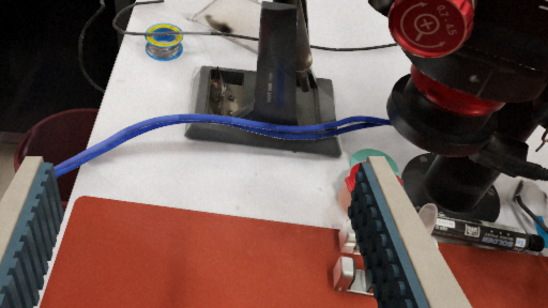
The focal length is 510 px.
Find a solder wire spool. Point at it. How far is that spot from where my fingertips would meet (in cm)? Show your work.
Where the fingertips would meet: pixel (204, 156), depth ≈ 14.5 cm
Solder wire spool: pixel (171, 52), depth ≈ 53.7 cm
Ahead = object depth - fingertip depth = 53.7 - 14.5 = 39.2 cm
Right of the fingertips ≈ -3.2 cm
Down from the fingertips ≈ -6.5 cm
Distance = sqrt(ahead^2 + right^2 + down^2) = sqrt(39.2^2 + (-3.2)^2 + (-6.5)^2) = 39.9 cm
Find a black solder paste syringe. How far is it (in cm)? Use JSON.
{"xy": [510, 242], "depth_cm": 38.8}
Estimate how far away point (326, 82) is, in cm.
49.6
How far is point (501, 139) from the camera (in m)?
0.319
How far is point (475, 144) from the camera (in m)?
0.306
